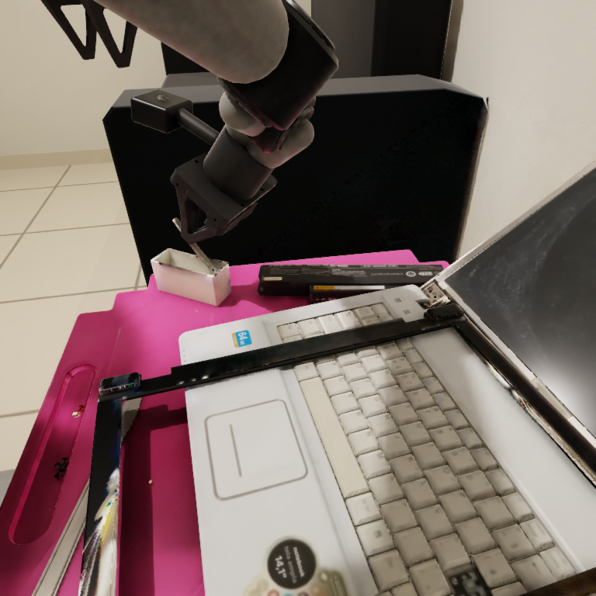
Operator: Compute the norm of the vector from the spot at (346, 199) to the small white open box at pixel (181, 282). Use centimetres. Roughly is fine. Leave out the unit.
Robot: 70
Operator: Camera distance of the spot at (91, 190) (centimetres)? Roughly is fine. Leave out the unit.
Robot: 204
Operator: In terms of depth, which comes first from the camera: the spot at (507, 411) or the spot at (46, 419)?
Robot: spot at (507, 411)
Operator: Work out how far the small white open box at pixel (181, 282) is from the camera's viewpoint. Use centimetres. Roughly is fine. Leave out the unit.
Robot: 53
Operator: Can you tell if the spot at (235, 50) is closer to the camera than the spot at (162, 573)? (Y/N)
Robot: Y.
